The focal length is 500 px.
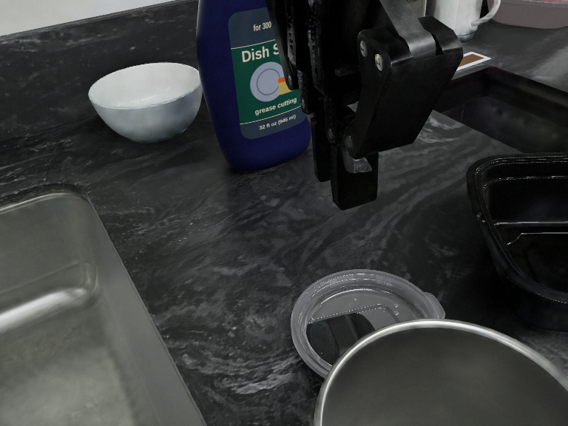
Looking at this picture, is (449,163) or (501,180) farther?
(449,163)

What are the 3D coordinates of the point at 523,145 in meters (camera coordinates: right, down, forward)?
(0.366, -0.103, 0.769)

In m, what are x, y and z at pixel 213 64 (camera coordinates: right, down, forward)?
(-0.056, -0.118, 0.403)

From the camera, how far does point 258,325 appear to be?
0.33 metres

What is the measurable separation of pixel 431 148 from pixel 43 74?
415 millimetres

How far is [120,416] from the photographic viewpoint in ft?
1.44

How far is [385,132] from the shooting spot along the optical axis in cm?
19.0

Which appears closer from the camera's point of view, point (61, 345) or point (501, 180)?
point (501, 180)

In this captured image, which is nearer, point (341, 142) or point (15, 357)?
point (341, 142)

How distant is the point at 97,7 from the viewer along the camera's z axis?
0.55m

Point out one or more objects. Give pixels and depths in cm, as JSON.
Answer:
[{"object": "white bowl", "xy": [171, 95], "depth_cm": 58.4}]

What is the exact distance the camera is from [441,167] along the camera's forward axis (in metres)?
0.46

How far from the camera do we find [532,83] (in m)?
0.60

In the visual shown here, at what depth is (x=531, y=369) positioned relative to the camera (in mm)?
180

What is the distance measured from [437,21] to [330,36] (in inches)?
1.67

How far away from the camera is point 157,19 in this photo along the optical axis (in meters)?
0.58

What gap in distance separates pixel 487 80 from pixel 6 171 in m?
0.57

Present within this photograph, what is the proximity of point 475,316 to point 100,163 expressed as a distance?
0.37 metres
